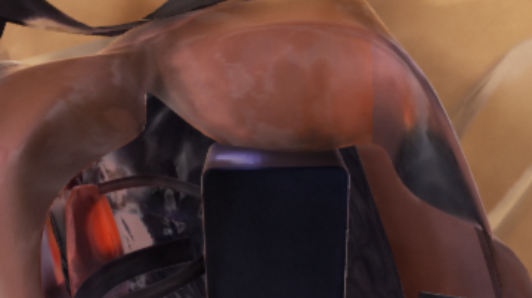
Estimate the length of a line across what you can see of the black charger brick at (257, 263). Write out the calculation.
Physical size ≈ 3.4 cm
Endpoints: (205, 262), (345, 267)
Apparent size = √((345 - 205)² + (267 - 262)²) = 140 px
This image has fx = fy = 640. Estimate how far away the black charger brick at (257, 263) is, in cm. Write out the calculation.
Distance = focal length × physical size / apparent size = 640 × 3.4 / 140 = 15.5 cm
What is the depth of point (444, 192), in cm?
13.5
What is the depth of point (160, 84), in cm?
17.6
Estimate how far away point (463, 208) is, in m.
0.14
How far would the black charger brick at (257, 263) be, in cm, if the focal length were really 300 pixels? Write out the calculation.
Distance = focal length × physical size / apparent size = 300 × 3.4 / 140 = 7.3 cm
